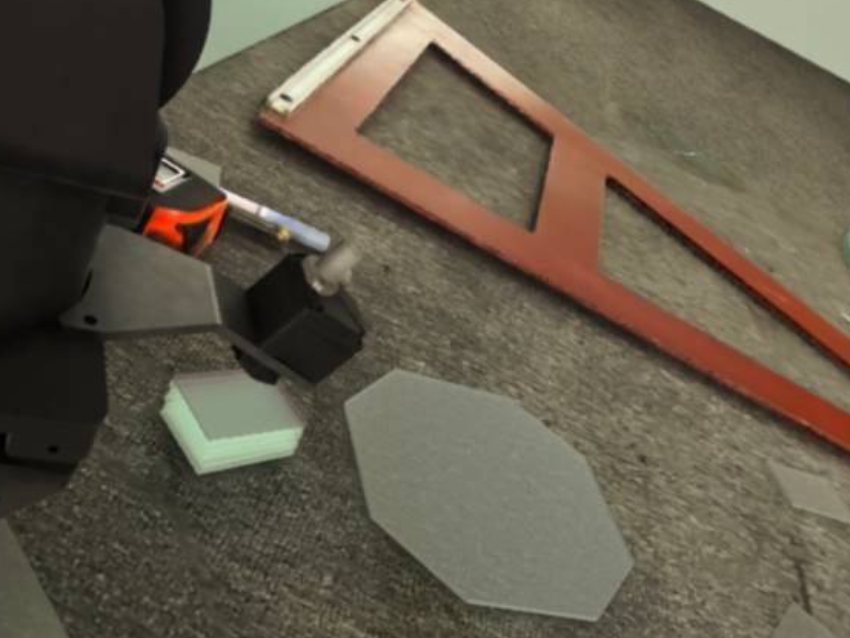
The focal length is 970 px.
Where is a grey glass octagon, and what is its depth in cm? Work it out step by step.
Pixel: (549, 557)
Endpoints: (365, 388), (608, 603)
Apparent span = √((608 − 365)² + (603 − 388)²) = 324 px
Actual span ≈ 15.0 cm
Distance from the camera = focal length × actual span / apparent span = 970 × 15.0 / 324 = 44.9 cm
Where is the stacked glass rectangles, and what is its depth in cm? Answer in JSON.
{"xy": [232, 400], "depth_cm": 41.0}
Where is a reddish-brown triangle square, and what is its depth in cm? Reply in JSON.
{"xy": [322, 105], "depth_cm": 72.5}
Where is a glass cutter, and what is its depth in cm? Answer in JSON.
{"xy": [251, 223], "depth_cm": 55.3}
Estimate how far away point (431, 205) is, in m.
0.670
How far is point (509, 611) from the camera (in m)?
0.410
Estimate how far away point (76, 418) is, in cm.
20.9
